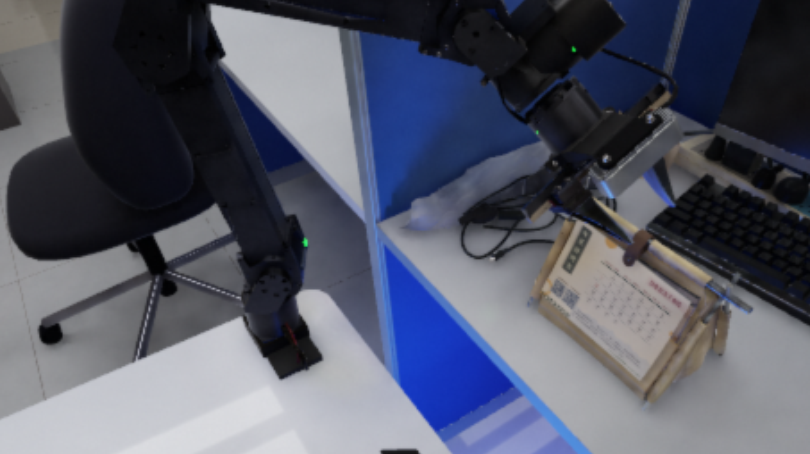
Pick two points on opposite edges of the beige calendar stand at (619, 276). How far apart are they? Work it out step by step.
True span ≈ 20.9 cm
Edge pixels: (563, 226), (706, 354)
Span in the image = √((706 - 563)² + (354 - 226)²) = 192 px
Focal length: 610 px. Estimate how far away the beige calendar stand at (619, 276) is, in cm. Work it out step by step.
Distance from the camera = focal length · true span / span in the image = 610 · 20.9 / 192 = 66.4 cm
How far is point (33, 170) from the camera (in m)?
1.43
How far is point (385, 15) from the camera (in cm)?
48.3
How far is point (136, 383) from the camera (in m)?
0.71
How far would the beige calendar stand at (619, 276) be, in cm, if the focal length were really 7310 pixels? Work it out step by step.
Distance from the camera = focal length · true span / span in the image = 7310 · 20.9 / 192 = 795.7 cm
